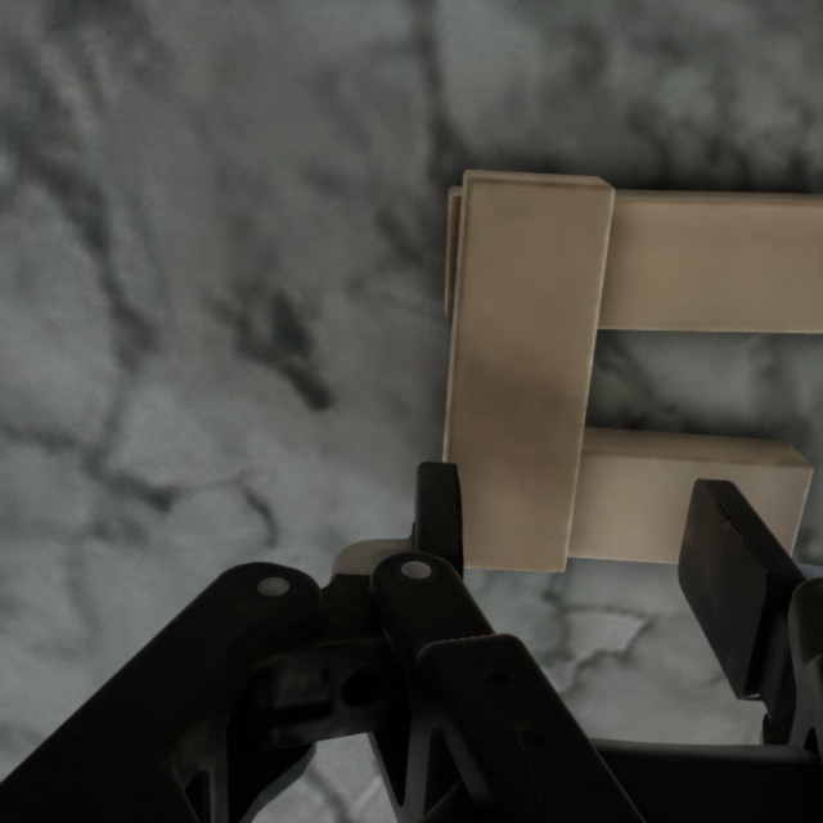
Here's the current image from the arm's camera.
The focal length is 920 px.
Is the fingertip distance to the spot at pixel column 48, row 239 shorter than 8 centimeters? No
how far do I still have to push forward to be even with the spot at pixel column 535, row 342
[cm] 0.5
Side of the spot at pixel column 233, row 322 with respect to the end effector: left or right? left
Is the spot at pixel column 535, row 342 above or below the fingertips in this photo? Above
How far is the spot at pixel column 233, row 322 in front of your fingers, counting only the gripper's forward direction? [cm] 3.4
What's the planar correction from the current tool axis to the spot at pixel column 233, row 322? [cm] left 6.7, up 2.8
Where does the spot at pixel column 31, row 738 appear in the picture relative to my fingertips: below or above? Below
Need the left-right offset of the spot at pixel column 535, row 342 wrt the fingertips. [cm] left 0.7
